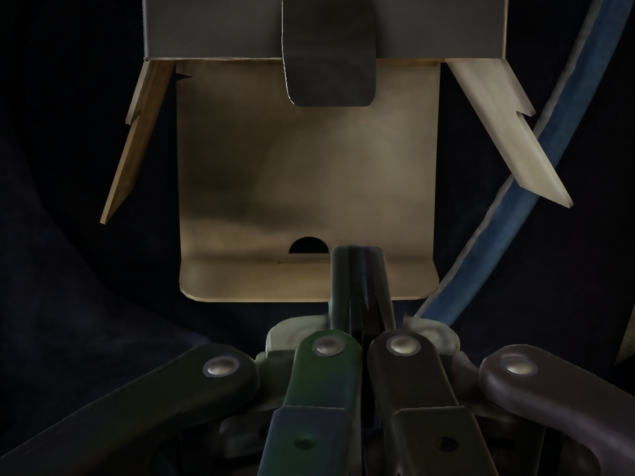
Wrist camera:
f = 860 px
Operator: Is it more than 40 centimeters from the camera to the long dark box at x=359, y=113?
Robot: no
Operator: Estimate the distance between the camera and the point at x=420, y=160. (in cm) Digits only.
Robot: 27.8
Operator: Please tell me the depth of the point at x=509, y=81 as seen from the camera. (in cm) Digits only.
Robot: 21.4
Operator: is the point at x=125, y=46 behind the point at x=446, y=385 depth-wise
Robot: yes
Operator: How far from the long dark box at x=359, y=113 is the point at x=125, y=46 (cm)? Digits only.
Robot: 7.5
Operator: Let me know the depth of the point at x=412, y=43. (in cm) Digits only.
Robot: 20.5
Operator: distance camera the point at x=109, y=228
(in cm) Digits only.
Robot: 27.1
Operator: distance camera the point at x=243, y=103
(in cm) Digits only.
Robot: 26.9
